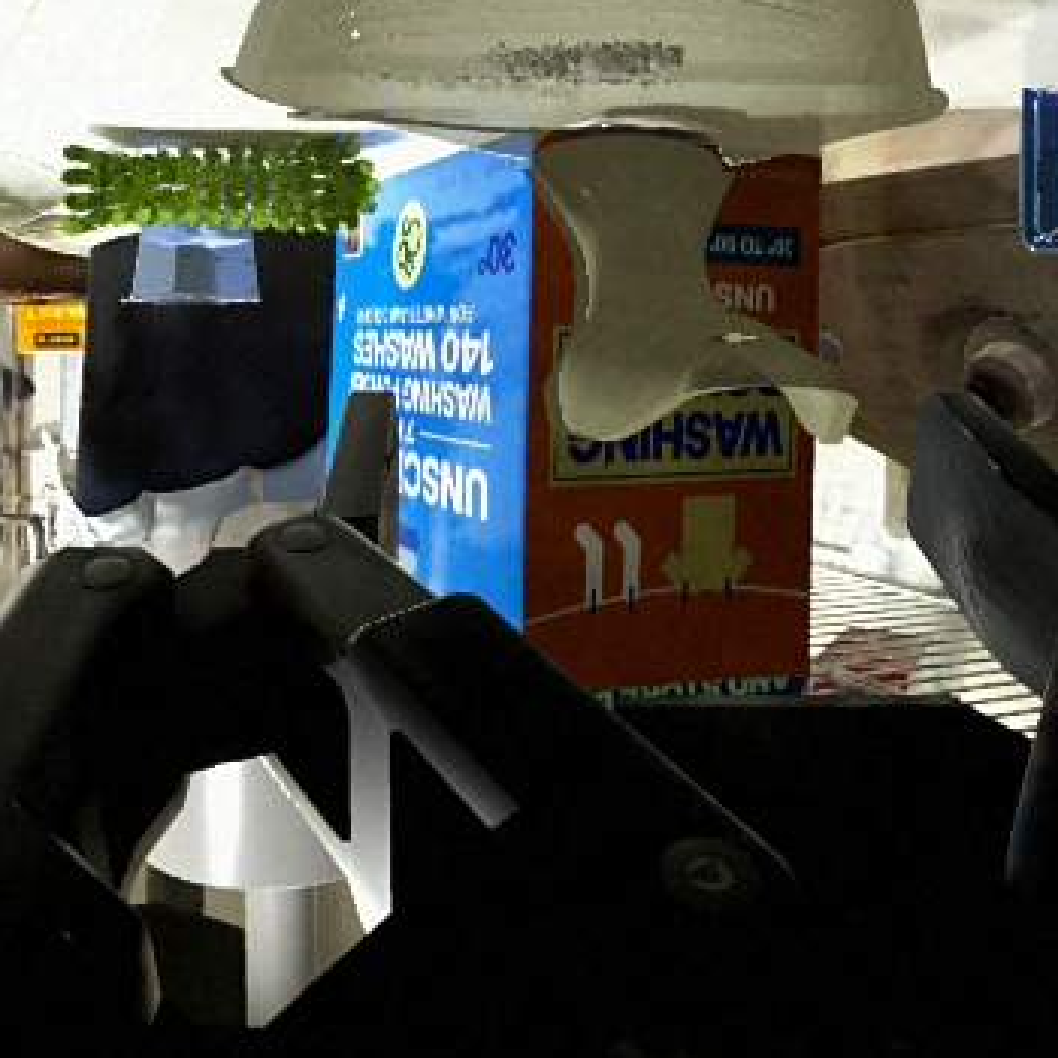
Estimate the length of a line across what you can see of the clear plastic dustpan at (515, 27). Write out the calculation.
Physical span ≈ 16.0 cm
Opposite edges: (251, 20), (924, 40)
Span in the image = √((924 - 251)² + (40 - 20)²) = 673 px
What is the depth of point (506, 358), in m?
0.528
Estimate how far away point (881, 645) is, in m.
0.898
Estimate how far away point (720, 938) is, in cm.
7.0
